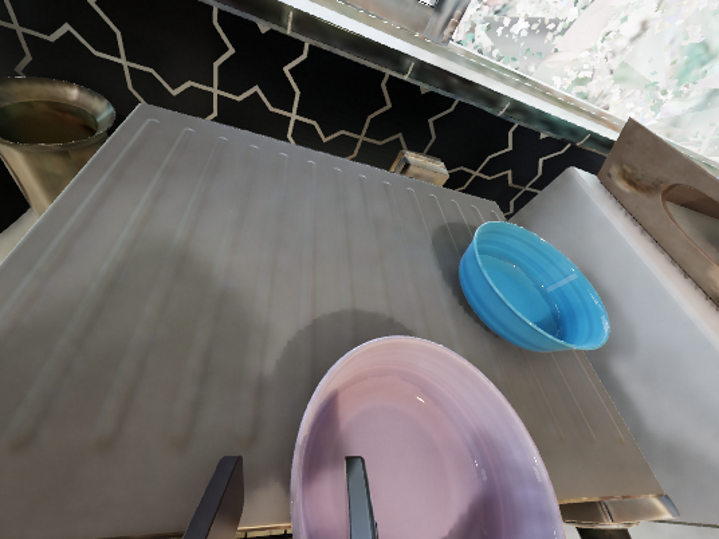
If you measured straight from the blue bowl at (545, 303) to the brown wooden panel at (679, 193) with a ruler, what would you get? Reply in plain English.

Straight-line distance, the blue bowl at (545, 303) to the brown wooden panel at (679, 193): 36.5 cm.

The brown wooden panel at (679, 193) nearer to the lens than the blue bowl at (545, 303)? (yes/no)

No

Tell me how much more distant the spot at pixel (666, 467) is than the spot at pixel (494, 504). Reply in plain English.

Seen from the camera, the spot at pixel (666, 467) lies further off than the spot at pixel (494, 504) by about 12.9 cm.

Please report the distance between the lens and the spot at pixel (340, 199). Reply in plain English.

From the lens, the spot at pixel (340, 199) is about 26.0 cm away.

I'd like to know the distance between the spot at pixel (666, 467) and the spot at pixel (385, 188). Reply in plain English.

As the crow flies, the spot at pixel (666, 467) to the spot at pixel (385, 188) is 34.9 cm.

